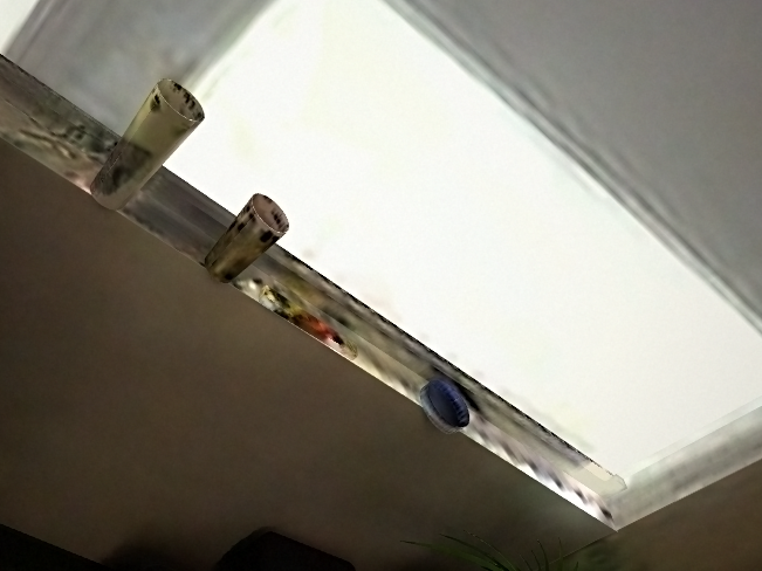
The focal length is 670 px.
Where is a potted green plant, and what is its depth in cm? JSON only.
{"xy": [492, 568], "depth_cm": 98.9}
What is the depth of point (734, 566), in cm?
133.2
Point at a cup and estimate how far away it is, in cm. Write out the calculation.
Location: (224, 258)
Edges: (218, 280), (277, 204)
Size in the image = sqrt((277 - 218)^2 + (280 - 204)^2) = 96 px
True size ≈ 12.8 cm
Distance from the camera = focal length * true size / size in the image = 670 * 12.8 / 96 = 89.3 cm
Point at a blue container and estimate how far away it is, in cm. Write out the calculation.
Location: (439, 412)
Edges: (427, 383), (461, 429)
Size in the image = sqrt((461 - 427)^2 + (429 - 383)^2) = 57 px
True size ≈ 9.3 cm
Distance from the camera = focal length * true size / size in the image = 670 * 9.3 / 57 = 109.3 cm
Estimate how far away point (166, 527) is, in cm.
124.5
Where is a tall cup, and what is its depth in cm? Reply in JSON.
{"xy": [174, 115], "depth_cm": 74.4}
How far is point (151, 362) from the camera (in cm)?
99.5
